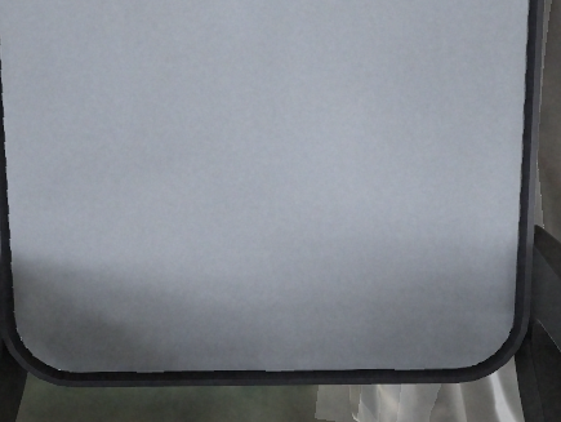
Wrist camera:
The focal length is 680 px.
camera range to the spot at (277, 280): 9.6 centimetres
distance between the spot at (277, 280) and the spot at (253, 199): 1.2 centimetres
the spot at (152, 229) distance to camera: 9.6 centimetres
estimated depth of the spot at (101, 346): 9.9 centimetres
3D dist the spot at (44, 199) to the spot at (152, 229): 1.5 centimetres
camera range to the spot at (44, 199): 9.5 centimetres
